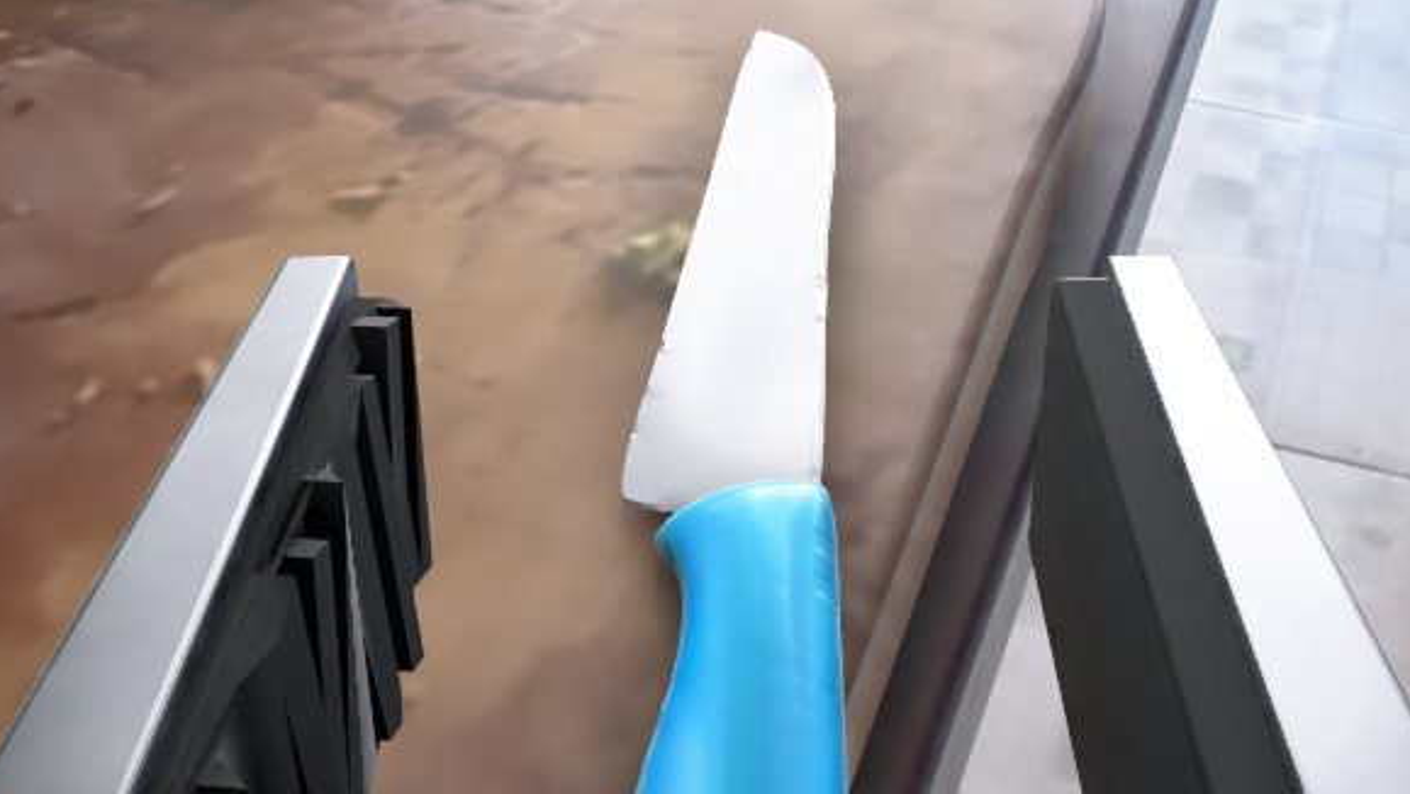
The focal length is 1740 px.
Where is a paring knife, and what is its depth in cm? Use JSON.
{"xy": [753, 702], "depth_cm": 16.4}
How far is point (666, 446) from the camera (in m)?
0.199
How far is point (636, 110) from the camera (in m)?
0.257
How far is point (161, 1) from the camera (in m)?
0.280
